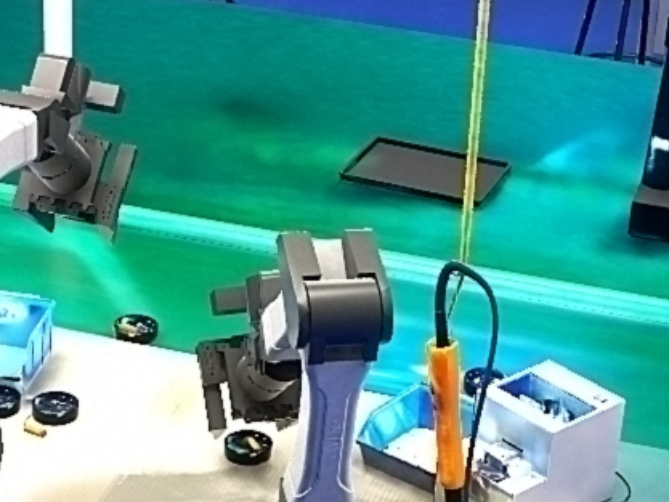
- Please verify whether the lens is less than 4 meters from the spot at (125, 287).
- yes
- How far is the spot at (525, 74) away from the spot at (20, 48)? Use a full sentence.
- The distance separating the spot at (525, 74) and the spot at (20, 48) is roughly 0.88 meters.
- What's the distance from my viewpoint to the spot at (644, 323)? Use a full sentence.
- The distance from the camera to the spot at (644, 323) comes out to 2.75 meters.
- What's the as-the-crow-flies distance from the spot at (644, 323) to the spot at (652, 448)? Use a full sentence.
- Measured point to point, the spot at (644, 323) and the spot at (652, 448) are 0.33 meters apart.
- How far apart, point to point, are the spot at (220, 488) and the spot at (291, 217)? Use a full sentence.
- The straight-line distance between the spot at (220, 488) and the spot at (291, 217) is 0.75 meters.
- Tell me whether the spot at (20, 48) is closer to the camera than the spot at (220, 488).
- no
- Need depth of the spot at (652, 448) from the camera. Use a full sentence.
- The distance between the lens and the spot at (652, 448) is 2.44 meters.
